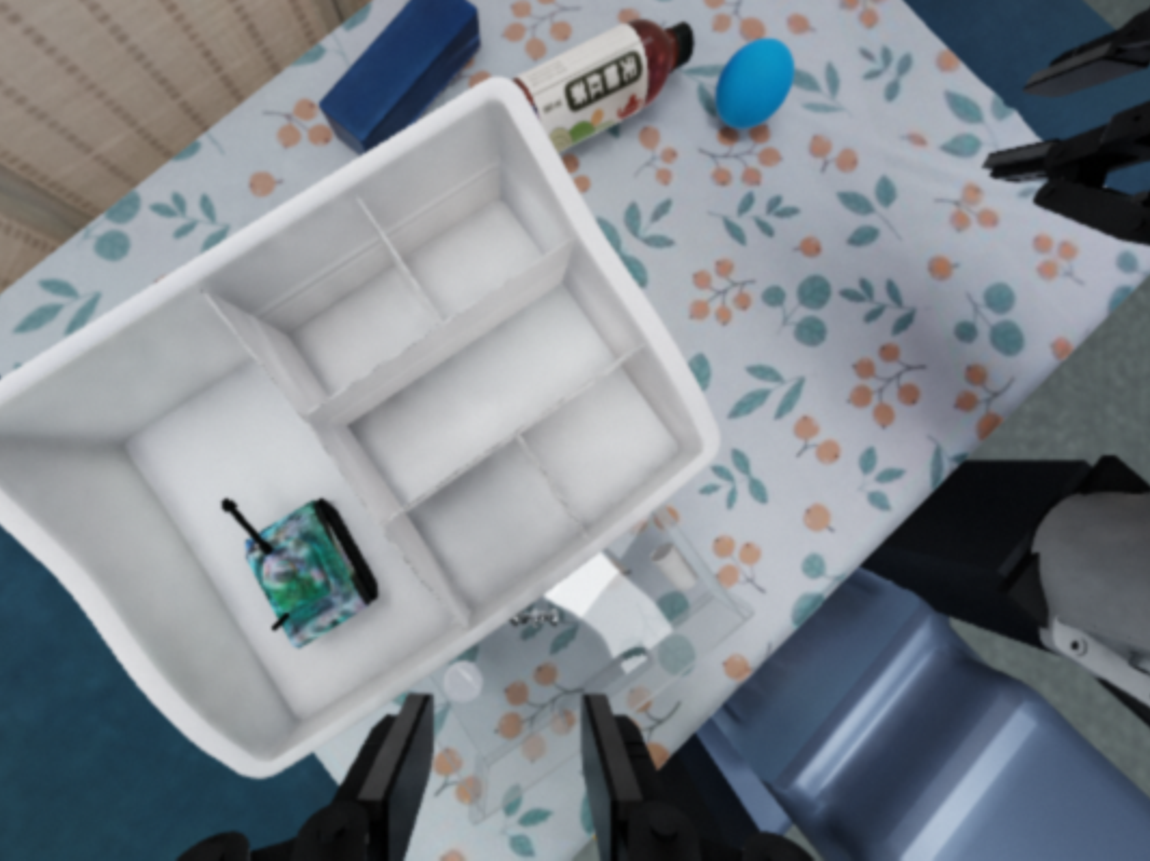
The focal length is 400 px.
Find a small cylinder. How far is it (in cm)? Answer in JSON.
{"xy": [674, 564], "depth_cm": 27.2}
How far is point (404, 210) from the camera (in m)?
0.154
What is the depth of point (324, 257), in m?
0.151
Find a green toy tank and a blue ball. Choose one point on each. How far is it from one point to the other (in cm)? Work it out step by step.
Green toy tank: pixel (320, 547), depth ≈ 15.7 cm
Blue ball: pixel (743, 83), depth ≈ 35.0 cm
Difference across the image ≈ 44.1 cm
Depth difference = 35.0 − 15.7 = 19.3 cm
Distance = √(difference across the image² + depth difference²) = √(44.1² + 19.3²) = 48.1 cm
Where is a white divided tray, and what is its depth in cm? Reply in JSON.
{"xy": [551, 272], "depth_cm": 16.3}
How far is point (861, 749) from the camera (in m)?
0.395
